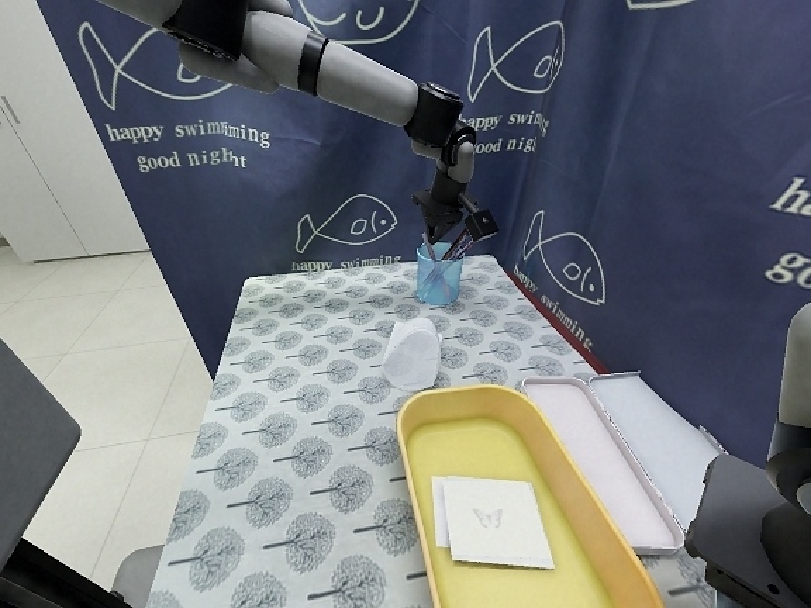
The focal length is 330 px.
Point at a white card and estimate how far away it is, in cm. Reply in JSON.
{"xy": [480, 529], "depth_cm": 32.3}
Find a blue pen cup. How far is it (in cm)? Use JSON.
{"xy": [435, 289], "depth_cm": 62.8}
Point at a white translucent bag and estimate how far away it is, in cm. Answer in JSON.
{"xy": [401, 368], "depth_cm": 51.4}
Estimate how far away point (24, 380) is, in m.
0.290
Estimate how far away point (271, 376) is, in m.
0.514
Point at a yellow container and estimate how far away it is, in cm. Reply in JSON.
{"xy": [494, 434], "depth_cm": 41.8}
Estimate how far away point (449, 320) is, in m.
0.612
